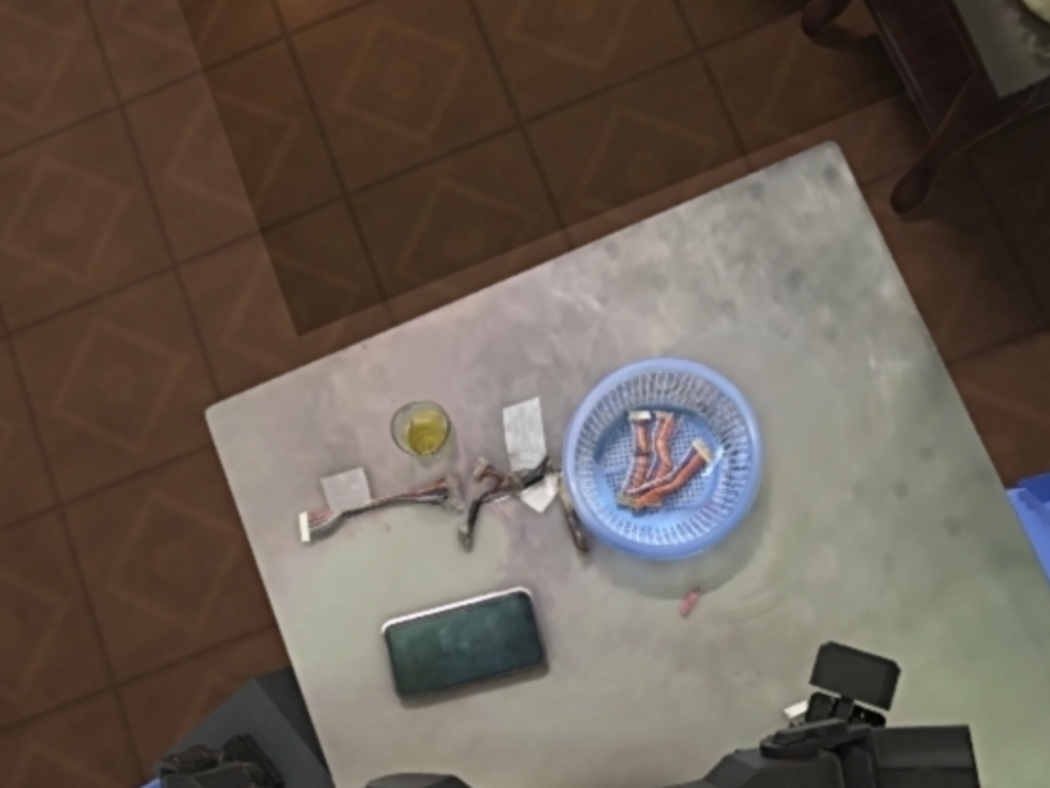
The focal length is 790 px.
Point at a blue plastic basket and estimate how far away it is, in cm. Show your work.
Position in the image: (577, 487)
Opposite edges: (662, 358), (662, 559)
Size in pixels = 559 - 358 = 201 px
Real size ≈ 19.3 cm
Depth = focal length · real size / size in pixels = 790 · 19.3 / 201 = 75.9 cm
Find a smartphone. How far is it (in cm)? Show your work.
Position in the image: (421, 662)
Opposite edges: (388, 662), (541, 624)
Size in pixels = √((541 - 388)² + (662 - 624)²) = 158 px
Real size ≈ 15.7 cm
Depth = focal length · real size / size in pixels = 790 · 15.7 / 158 = 78.5 cm
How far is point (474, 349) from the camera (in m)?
0.826
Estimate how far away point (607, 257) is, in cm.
82.4
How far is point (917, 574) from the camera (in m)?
0.767
